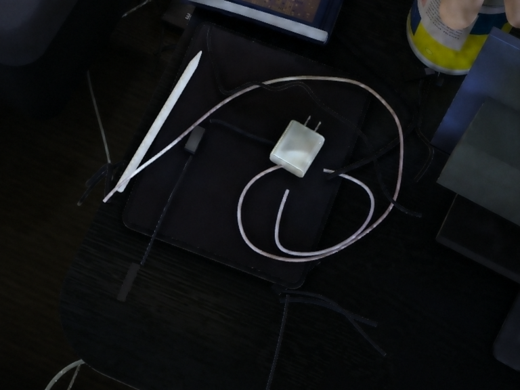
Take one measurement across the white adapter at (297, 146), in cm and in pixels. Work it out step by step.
Actual size ≈ 5.0 cm
Edges: (284, 168), (309, 128)
Size in the image = √((309 − 284)² + (168 − 128)²) = 47 px
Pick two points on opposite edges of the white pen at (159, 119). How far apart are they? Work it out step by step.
Actual size ≈ 16.4 cm
Edges: (125, 177), (201, 50)
Size in the image = √((201 − 125)² + (177 − 50)²) = 148 px
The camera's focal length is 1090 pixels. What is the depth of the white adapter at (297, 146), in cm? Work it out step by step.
Distance = focal length × actual size ÷ size in the image = 1090 × 5.0 ÷ 47 = 116.0 cm
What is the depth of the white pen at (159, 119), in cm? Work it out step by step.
Distance = focal length × actual size ÷ size in the image = 1090 × 16.4 ÷ 148 = 120.8 cm
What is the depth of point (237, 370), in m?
1.11
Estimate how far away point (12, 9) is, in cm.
152.6
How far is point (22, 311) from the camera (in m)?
1.86
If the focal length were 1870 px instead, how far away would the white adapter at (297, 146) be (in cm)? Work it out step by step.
Distance = focal length × actual size ÷ size in the image = 1870 × 5.0 ÷ 47 = 198.9 cm
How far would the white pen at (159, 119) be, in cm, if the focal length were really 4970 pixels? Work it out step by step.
Distance = focal length × actual size ÷ size in the image = 4970 × 16.4 ÷ 148 = 550.7 cm
